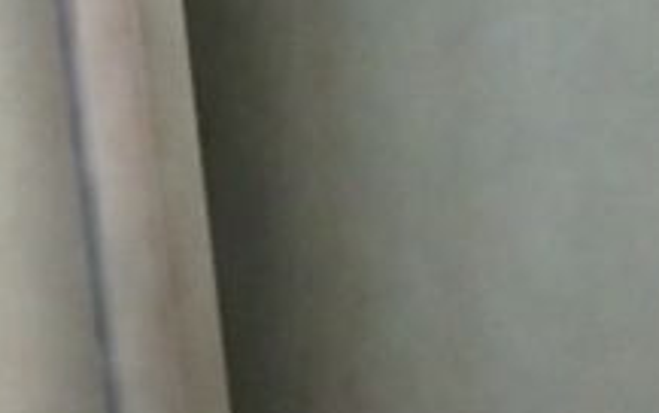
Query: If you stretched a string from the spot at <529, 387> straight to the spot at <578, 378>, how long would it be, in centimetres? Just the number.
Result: 0.4
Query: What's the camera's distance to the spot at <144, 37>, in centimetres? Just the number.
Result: 7.0
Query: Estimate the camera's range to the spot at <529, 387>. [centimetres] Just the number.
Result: 6.6
